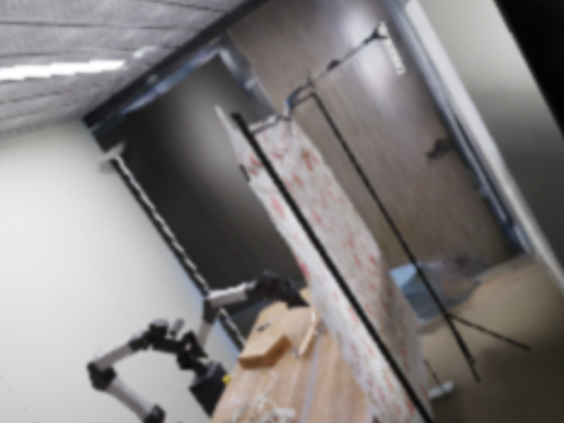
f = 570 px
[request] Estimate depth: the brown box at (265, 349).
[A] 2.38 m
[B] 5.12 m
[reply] [A]
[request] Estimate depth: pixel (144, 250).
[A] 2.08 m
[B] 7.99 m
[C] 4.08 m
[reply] [C]
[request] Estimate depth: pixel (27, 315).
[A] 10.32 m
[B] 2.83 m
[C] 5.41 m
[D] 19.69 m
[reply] [B]
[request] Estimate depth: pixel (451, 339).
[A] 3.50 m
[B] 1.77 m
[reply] [A]
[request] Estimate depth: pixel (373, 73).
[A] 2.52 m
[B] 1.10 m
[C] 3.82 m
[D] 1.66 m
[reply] [C]
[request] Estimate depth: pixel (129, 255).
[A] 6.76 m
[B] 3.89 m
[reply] [B]
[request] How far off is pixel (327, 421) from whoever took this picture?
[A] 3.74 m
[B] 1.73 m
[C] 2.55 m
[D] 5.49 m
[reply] [B]
